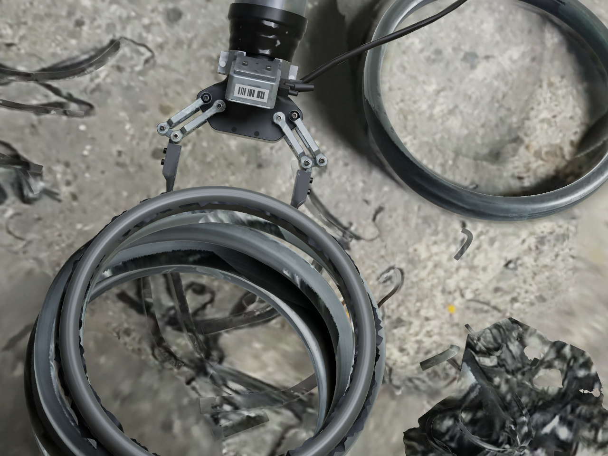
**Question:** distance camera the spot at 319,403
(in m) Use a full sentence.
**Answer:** The spot at 319,403 is at a depth of 1.78 m.

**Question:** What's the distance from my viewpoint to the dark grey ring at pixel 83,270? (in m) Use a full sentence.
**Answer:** The dark grey ring at pixel 83,270 sits 1.61 m from the camera.

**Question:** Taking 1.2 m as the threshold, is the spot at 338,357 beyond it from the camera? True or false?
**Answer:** true

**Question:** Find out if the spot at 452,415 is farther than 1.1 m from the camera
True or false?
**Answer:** true

